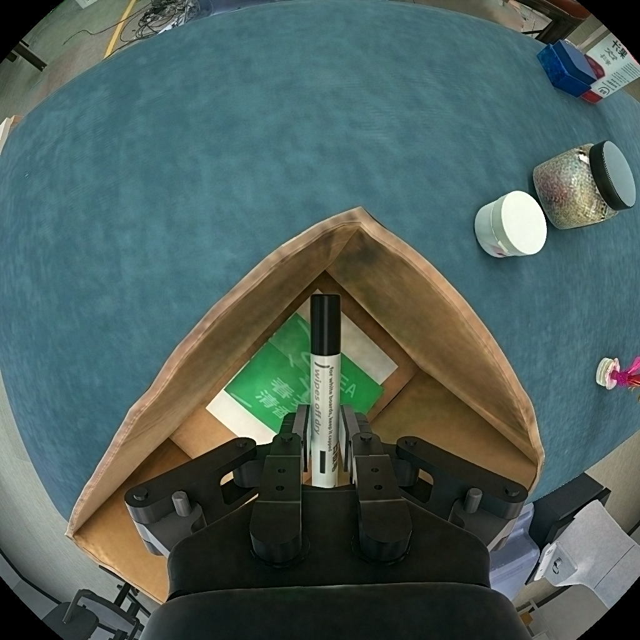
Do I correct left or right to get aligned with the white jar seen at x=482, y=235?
right
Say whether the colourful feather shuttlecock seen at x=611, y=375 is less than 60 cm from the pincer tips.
yes
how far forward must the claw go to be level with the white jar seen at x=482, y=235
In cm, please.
7.7 cm
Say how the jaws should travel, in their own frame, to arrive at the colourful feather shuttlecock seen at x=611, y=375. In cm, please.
right 38.1 cm / down 2.2 cm / forward 7.3 cm
